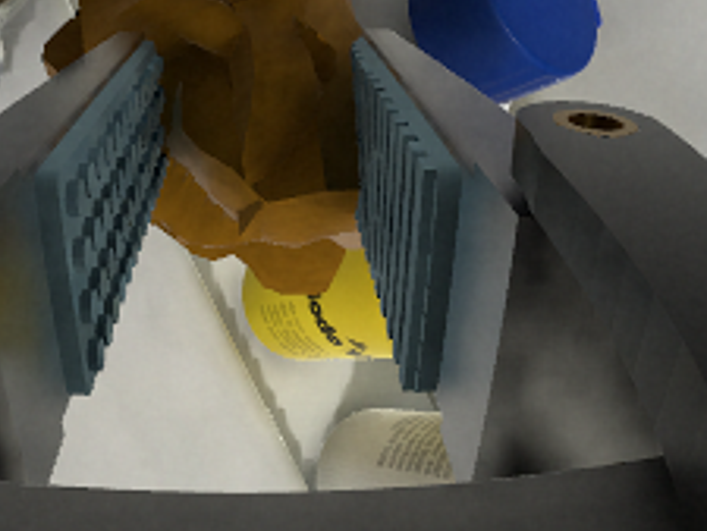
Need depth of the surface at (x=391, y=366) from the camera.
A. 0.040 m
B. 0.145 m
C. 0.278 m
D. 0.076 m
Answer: C. 0.278 m
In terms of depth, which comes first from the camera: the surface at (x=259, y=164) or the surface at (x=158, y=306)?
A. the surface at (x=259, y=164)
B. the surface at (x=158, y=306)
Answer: A. the surface at (x=259, y=164)
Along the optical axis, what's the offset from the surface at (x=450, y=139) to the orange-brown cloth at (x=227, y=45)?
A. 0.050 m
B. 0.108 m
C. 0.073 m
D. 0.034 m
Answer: D. 0.034 m
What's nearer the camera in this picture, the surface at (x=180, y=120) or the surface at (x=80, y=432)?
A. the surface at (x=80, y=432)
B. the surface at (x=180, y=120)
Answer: B. the surface at (x=180, y=120)
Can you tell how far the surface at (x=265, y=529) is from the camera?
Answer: 0.023 m
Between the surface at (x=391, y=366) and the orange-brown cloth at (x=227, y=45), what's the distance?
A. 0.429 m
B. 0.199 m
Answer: B. 0.199 m
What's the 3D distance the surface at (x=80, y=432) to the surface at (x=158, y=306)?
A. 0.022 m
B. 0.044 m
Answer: B. 0.044 m
